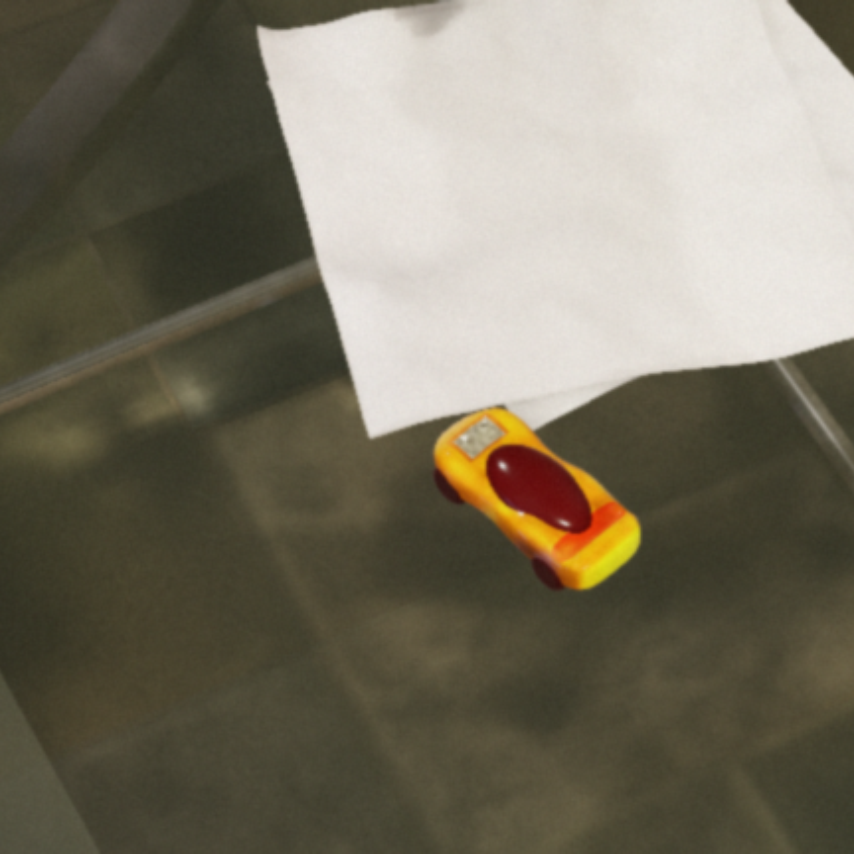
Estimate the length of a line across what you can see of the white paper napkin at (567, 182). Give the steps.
True size ~ 16.4 cm
Opposite edges: (310, 233), (810, 134)
Size in the image = sqrt((810 - 310)**2 + (233 - 134)**2) = 510 px
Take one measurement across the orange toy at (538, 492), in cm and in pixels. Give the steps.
True size ~ 2.8 cm
Opposite edges: (504, 532), (565, 462)
Size in the image = sqrt((565 - 504)**2 + (532 - 462)**2) = 93 px
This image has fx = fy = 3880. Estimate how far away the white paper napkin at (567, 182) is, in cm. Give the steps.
Depth = focal length * true size / size in the image = 3880 * 16.4 / 510 = 124.8 cm
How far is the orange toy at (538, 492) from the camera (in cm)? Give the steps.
Depth = focal length * true size / size in the image = 3880 * 2.8 / 93 = 116.8 cm
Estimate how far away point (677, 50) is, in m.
1.275
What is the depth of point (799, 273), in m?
1.222
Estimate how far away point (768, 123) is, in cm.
125.5
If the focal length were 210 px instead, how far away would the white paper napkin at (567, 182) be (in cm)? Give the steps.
Depth = focal length * true size / size in the image = 210 * 16.4 / 510 = 6.8 cm
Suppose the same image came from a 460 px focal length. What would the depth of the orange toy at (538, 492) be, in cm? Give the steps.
Depth = focal length * true size / size in the image = 460 * 2.8 / 93 = 13.8 cm
